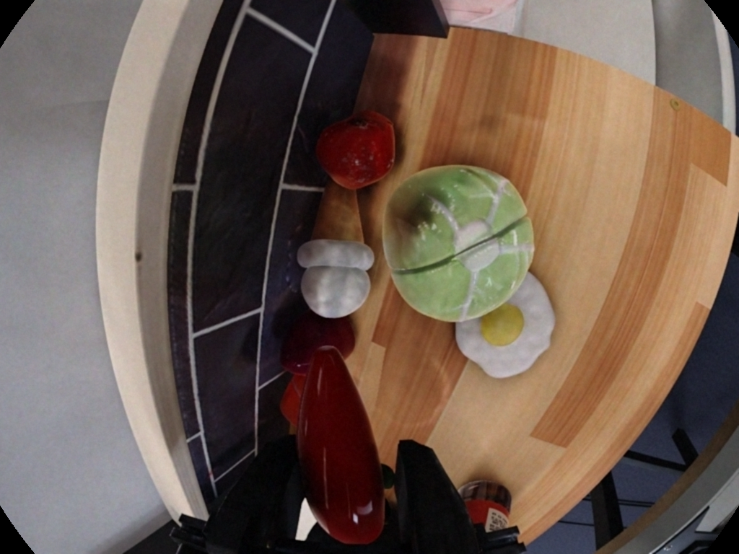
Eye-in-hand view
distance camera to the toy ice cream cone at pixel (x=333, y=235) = 145 mm
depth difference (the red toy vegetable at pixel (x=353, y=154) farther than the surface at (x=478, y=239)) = 37 mm
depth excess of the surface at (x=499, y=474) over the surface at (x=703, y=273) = 73 mm
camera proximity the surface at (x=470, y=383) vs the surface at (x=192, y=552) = the surface at (x=192, y=552)
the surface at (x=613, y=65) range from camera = 172 mm
